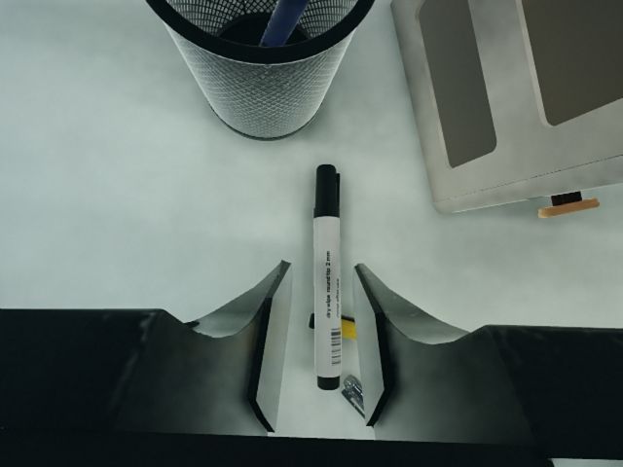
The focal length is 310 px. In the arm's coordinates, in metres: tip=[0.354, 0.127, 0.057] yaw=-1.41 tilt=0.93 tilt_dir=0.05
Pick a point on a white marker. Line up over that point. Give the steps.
White marker: pixel (325, 267)
Going straight down, the gripper lands at: (307, 257)
Error right in the image: about 0.008 m
Error up in the image: about -0.005 m
Image right, in the arm's axes = (cos(yaw), sin(yaw)) = (cos(-1.41), sin(-1.41)) = (0.160, -0.987)
Image up, in the arm's axes = (-sin(yaw), cos(yaw)) = (0.987, 0.160)
Move = error right * image right + error up * image up = 0.008 * (0.160, -0.987) + (-0.005) * (0.987, 0.160) = (-0.004, -0.009) m
New position = tip + move = (0.354, 0.127) + (-0.004, -0.009) = (0.350, 0.118) m
Length of the move = sqrt((-0.004)^2 + (-0.009)^2) = 0.010 m
Already lined up (within 0.02 m)? 0.010 < 0.02, so yes
